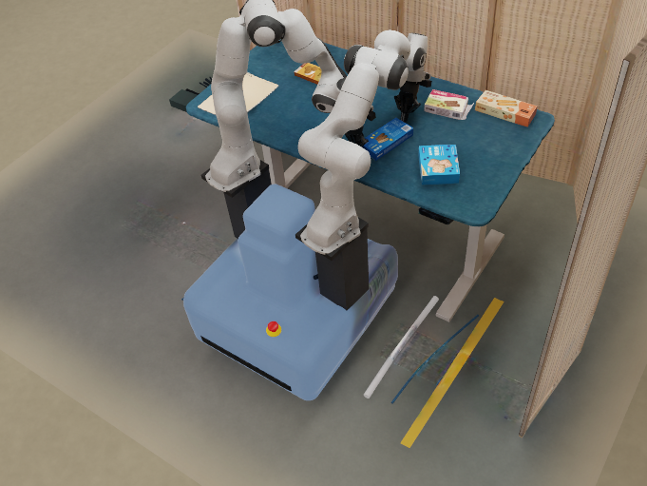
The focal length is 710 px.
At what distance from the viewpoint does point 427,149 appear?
8.951ft

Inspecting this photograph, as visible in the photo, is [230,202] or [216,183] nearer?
[216,183]

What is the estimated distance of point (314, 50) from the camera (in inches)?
94.80

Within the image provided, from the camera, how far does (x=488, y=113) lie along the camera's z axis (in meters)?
2.911

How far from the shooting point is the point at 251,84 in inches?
123.91

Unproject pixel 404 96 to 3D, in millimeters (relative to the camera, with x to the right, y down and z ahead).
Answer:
(323, -585, 2838)

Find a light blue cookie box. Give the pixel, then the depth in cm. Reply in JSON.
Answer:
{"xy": [434, 160], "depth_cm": 268.6}

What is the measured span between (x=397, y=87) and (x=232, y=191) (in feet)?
2.510

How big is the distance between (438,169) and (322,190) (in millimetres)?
513

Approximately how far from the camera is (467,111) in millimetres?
2930

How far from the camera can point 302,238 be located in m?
2.513

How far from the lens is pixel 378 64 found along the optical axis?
90.32 inches

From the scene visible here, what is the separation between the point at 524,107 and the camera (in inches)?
112.60

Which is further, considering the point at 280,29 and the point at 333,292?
the point at 333,292

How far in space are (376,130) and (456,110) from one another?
344 millimetres

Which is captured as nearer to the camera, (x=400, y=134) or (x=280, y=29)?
(x=280, y=29)

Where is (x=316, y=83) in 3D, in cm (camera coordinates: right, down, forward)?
(-2.9, -70.0, 312.0)

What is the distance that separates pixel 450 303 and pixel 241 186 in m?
1.109

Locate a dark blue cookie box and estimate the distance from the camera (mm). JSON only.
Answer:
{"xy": [384, 145], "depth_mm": 2780}
